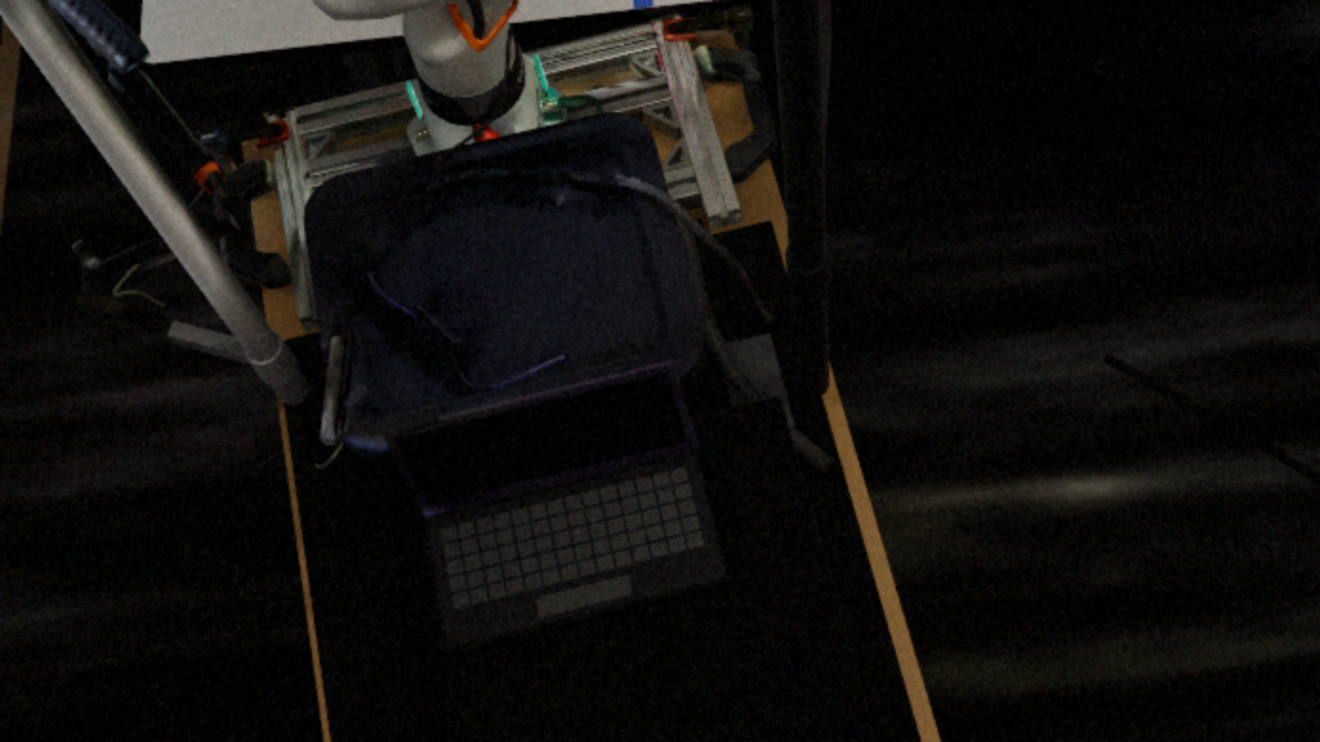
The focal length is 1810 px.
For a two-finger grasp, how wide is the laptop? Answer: approximately 0.27m
